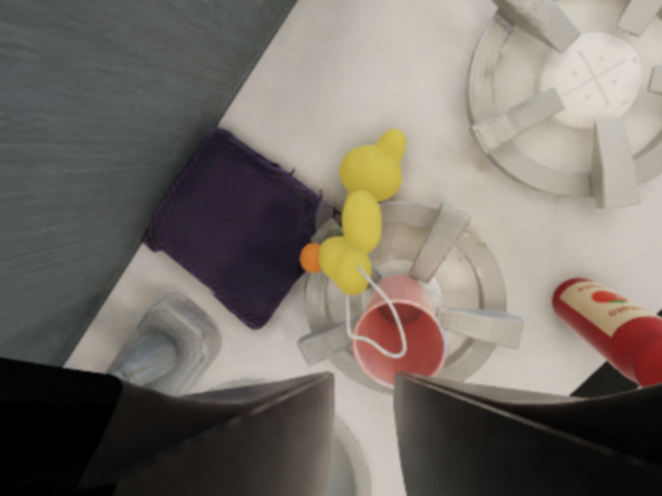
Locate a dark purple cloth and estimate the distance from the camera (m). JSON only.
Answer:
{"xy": [250, 226], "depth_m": 0.211}

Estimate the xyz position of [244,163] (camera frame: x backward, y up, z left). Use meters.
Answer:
(-0.201, 0.060, 0.056)

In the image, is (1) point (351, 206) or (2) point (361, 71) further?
(2) point (361, 71)

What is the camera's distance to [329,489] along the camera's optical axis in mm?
299

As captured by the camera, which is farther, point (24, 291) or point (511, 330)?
point (24, 291)

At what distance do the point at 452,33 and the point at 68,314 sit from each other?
1.068 ft

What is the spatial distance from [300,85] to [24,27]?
126 mm

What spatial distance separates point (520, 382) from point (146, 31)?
285mm

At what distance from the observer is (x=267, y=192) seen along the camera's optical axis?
0.662 ft

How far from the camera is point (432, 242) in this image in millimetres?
169

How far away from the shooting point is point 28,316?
21.2 cm

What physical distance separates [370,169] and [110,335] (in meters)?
0.251

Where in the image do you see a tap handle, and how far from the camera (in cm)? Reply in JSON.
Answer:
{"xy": [143, 357], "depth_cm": 21.7}

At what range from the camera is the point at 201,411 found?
0.021 m

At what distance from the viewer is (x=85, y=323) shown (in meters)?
0.276

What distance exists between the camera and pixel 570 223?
0.170 meters

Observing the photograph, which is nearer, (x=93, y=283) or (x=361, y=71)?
(x=361, y=71)

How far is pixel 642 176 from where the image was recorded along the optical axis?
14.7 centimetres

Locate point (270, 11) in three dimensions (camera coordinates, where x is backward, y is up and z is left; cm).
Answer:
(-16.7, 14.7, 3.5)
